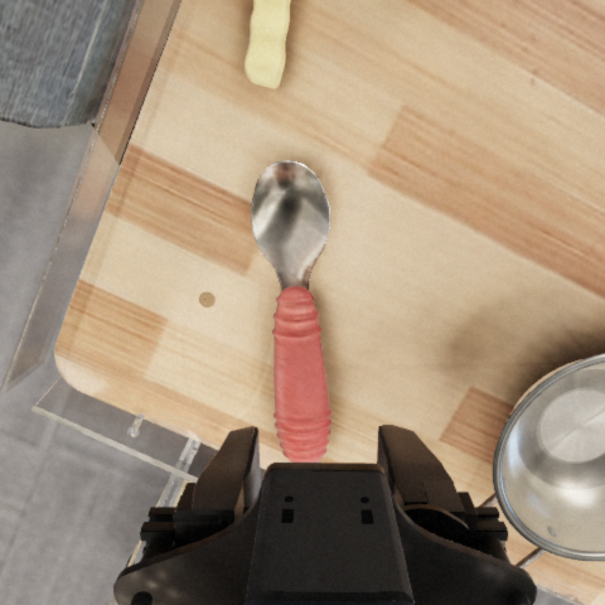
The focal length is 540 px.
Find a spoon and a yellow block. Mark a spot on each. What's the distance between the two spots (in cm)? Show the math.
Spoon: pixel (285, 243), depth: about 22.0 cm
Yellow block: pixel (271, 37), depth: about 19.1 cm
Difference in the image plane: about 7.0 cm
Depth difference = 22.0 - 19.1 = 2.9 cm
Total distance = sqrt(difference in the image plane^2 + depth difference^2) = sqrt(7.0^2 + 2.9^2) = 7.6 cm
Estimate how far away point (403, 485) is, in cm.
15.1
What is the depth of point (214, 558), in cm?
12.7
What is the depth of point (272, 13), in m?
0.188
